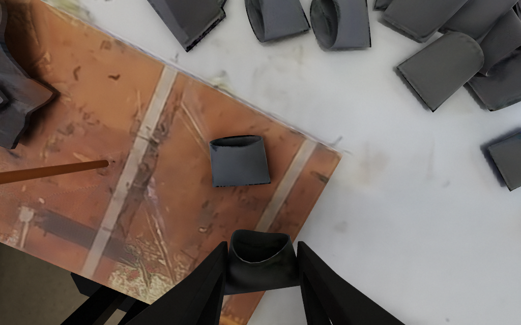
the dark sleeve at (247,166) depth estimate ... 11 cm
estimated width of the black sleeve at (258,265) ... 4 cm
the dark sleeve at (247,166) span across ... 4 cm
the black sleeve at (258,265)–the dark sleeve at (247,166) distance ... 6 cm
